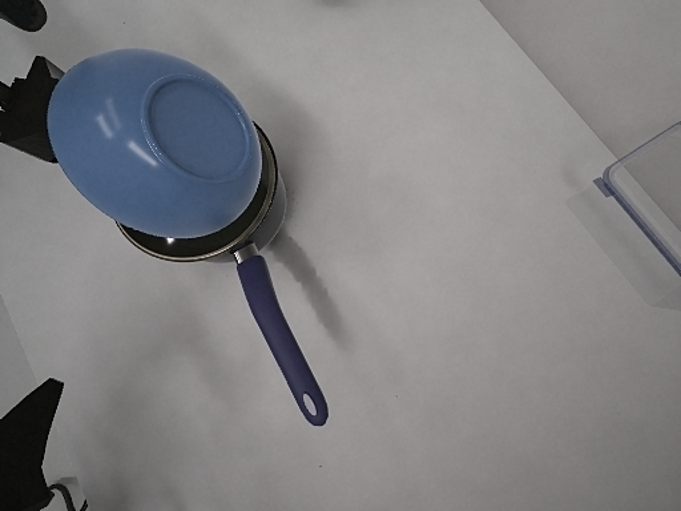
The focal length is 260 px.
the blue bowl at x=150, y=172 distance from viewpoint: 5.6 in.
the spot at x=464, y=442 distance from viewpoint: 11.3 in.
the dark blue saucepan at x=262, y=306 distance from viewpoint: 8.7 in.
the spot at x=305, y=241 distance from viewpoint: 12.8 in.
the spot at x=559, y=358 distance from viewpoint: 11.8 in.
